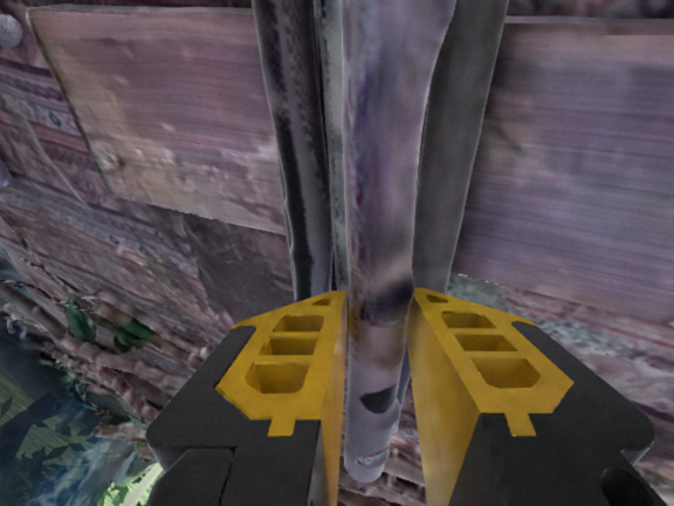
Query: Give me the depth of the spot at pixel (441, 116).
Result: 13.4cm
Query: Determine the distance from the spot at pixel (667, 19) to the spot at pixel (302, 176).
Result: 14.2cm
Query: What is the direct line distance between the spot at pixel (151, 459) and the spot at pixel (128, 101)?
Result: 65.7cm
Query: From where this photo was taken, how far away is the spot at pixel (659, 75)?
Result: 11.7cm
Query: How far away does the spot at pixel (667, 19) sit from the point where this was shot?
Result: 12.2cm
Query: Compare the spot at pixel (302, 176) with the spot at pixel (128, 101): which one is closer to the camera?
Result: The spot at pixel (302, 176)
